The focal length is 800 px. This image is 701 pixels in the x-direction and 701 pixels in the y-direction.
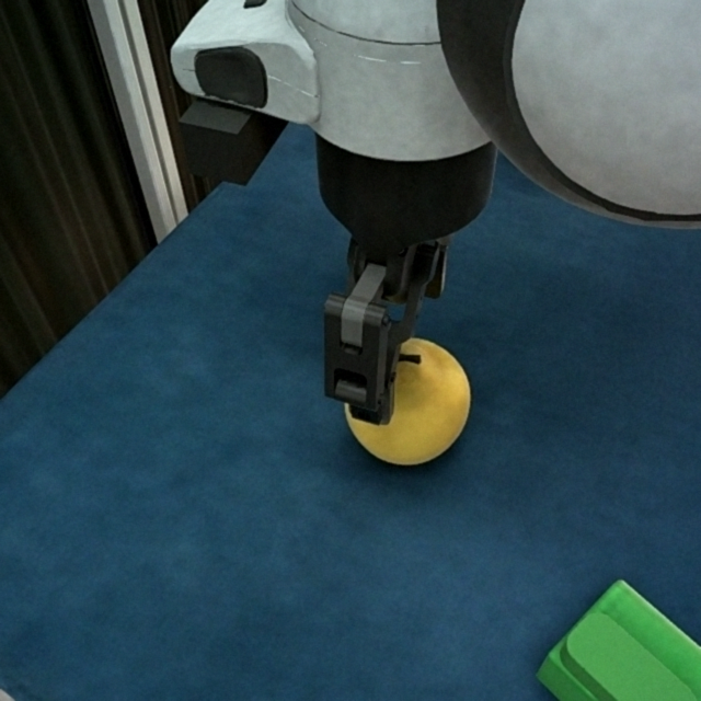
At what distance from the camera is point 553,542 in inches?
18.01

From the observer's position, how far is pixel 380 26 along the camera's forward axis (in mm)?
248

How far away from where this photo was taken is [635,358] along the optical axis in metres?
0.536

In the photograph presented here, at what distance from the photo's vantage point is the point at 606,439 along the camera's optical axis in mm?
498

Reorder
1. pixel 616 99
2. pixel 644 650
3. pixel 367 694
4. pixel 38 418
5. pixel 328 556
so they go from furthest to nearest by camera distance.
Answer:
1. pixel 38 418
2. pixel 328 556
3. pixel 367 694
4. pixel 644 650
5. pixel 616 99

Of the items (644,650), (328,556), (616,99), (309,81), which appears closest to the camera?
(616,99)

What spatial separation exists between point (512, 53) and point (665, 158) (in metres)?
0.035

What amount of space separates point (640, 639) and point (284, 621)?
18.1cm

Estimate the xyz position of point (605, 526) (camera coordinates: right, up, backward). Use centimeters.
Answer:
(14.7, -10.1, -46.3)

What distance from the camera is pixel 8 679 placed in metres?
0.417

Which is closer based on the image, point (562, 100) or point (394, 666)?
point (562, 100)

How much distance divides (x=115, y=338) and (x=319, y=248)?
162 millimetres

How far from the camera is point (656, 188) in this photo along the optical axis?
6.17 inches

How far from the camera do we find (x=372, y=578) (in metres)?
0.446

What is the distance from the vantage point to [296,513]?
0.471 meters

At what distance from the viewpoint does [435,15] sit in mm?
245

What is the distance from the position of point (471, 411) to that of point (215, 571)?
18.6 centimetres

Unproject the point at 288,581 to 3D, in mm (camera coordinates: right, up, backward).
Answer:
(-34, -128, -446)

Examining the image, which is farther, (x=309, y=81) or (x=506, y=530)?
(x=506, y=530)

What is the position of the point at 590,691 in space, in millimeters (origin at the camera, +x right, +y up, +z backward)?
(112, -159, -374)

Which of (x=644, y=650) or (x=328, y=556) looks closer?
(x=644, y=650)

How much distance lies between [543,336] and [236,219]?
25.1cm

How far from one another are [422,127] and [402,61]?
26mm
